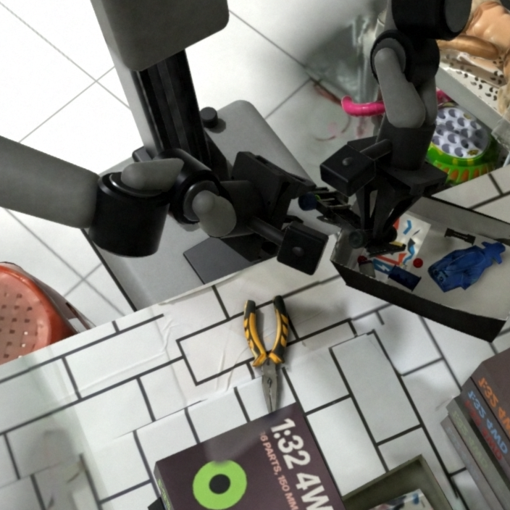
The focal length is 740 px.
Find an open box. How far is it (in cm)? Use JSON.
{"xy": [471, 314], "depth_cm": 92.0}
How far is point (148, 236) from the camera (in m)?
0.662
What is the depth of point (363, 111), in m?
1.493
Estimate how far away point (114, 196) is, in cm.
63.5
